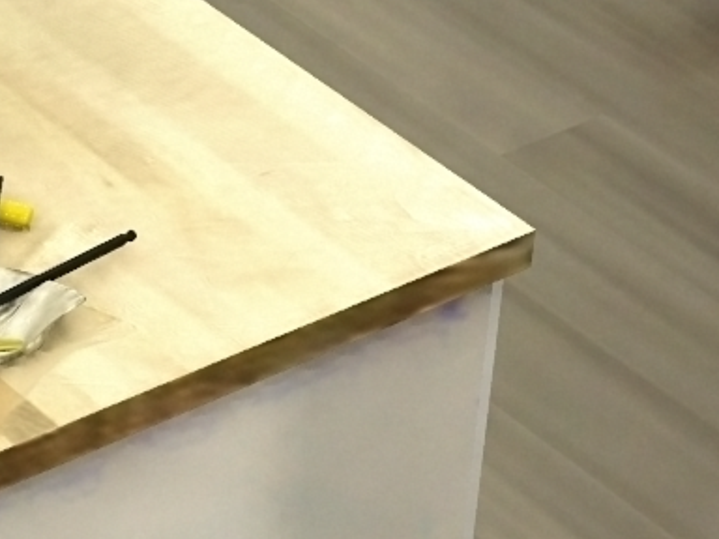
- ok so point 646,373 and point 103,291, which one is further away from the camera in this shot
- point 646,373
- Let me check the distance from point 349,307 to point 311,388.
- 0.09 m
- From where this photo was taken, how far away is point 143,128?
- 3.13 m
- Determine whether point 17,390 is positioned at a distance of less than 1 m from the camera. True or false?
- false
